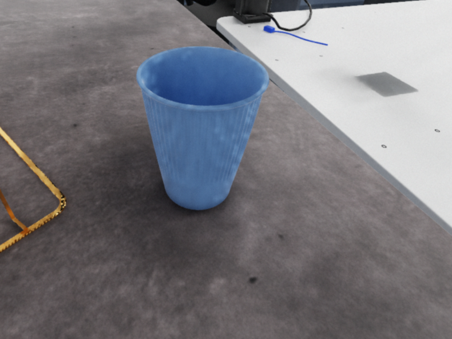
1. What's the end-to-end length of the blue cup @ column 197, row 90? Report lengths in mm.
Roughly 110 mm at its longest.
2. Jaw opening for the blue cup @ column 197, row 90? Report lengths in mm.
Roughly 71 mm.
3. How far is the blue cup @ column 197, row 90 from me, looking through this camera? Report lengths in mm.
Looks like 232 mm.
